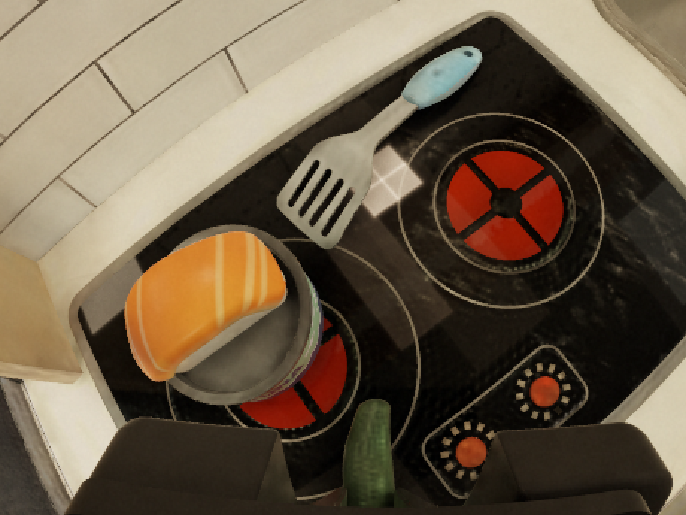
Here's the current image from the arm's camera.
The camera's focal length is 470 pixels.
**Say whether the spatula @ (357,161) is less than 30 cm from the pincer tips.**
Yep.

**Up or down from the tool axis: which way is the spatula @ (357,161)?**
Up.

